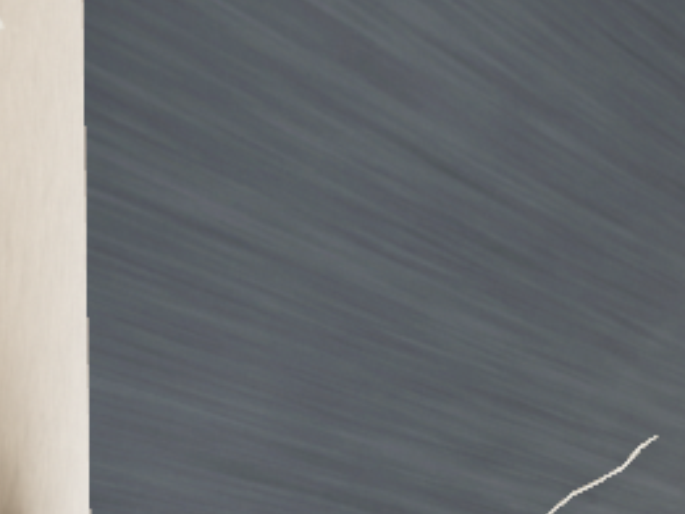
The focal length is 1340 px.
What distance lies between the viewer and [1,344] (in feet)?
0.313

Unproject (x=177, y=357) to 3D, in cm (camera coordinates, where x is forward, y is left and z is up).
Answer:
(32.6, 4.0, -2.5)

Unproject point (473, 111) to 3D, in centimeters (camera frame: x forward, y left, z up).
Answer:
(33.9, -3.2, 3.6)

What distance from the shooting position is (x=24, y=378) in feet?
0.345

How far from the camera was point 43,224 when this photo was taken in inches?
4.35

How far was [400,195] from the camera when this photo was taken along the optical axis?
0.340 m

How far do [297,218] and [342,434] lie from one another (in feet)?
0.250

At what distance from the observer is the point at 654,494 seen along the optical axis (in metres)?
0.475

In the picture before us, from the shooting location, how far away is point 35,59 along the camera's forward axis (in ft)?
0.339

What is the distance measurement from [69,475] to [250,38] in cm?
17.3

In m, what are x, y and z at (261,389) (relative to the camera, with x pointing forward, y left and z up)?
(0.347, 0.021, -0.034)

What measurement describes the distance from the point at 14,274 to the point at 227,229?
0.216 meters

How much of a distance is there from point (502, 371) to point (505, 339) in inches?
0.45

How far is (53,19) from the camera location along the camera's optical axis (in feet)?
0.362

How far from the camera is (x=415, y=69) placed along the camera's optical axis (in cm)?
32.2

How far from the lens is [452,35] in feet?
1.059

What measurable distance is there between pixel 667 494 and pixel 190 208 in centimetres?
24.5

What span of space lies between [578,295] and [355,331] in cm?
7.7
